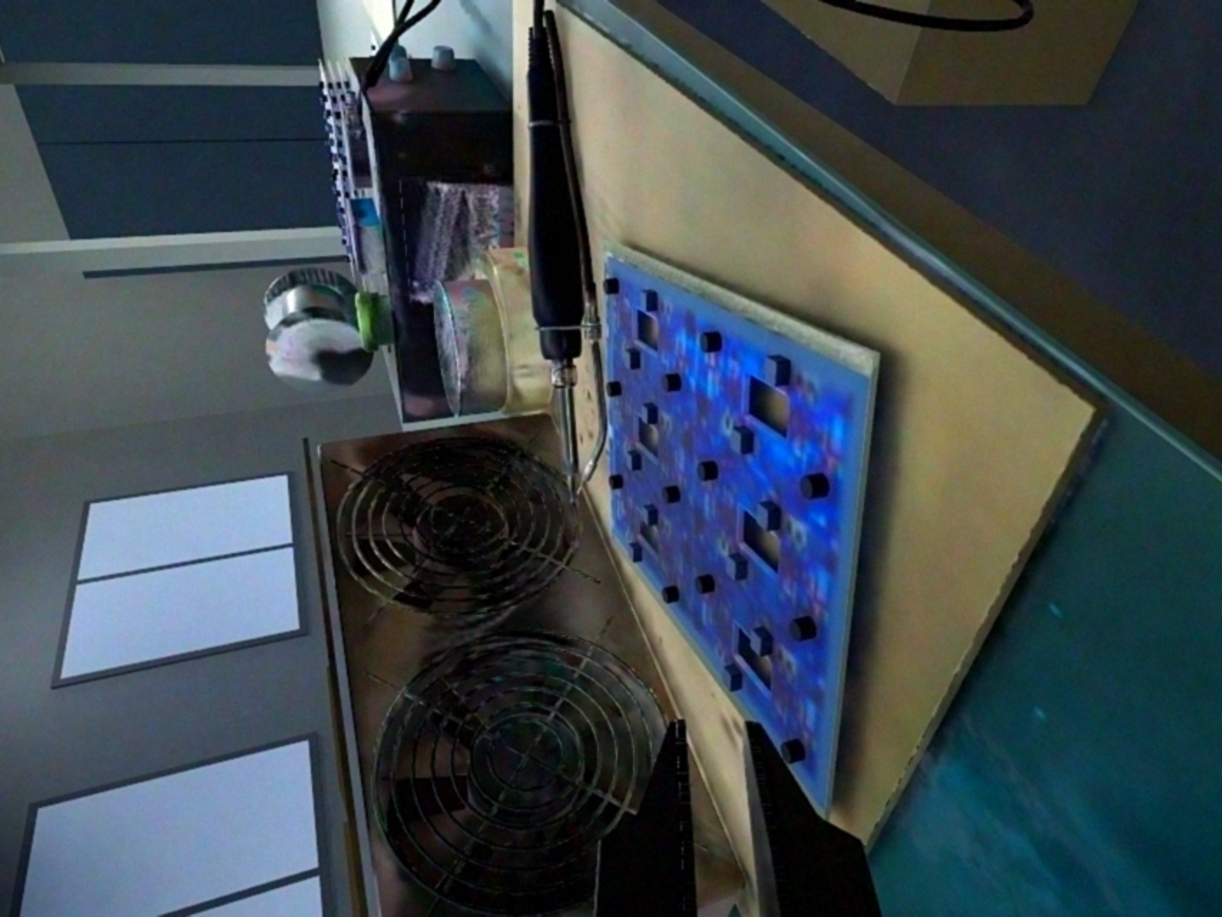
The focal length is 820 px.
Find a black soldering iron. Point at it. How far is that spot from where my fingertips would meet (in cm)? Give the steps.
Where the fingertips would meet: pixel (713, 725), depth ~ 15.5 cm
Black soldering iron: pixel (565, 229), depth ~ 33.9 cm
Ahead = object depth - fingertip depth = 33.9 - 15.5 = 18.4 cm
Right of the fingertips ~ -4.8 cm
Down from the fingertips ~ -14.5 cm
Straight-line distance = sqrt(ahead**2 + right**2 + down**2) = sqrt(18.4**2 + (-4.8)**2 + (-14.5)**2) = 23.9 cm
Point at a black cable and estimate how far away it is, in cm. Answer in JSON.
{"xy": [997, 26], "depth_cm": 32.0}
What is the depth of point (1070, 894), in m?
0.150
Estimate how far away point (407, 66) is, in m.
0.451
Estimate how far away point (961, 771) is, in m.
0.173
